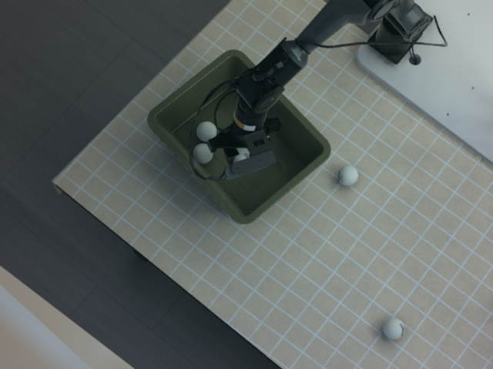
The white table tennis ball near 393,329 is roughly 0.04 meters across.
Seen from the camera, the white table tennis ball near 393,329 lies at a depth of 1.87 meters.
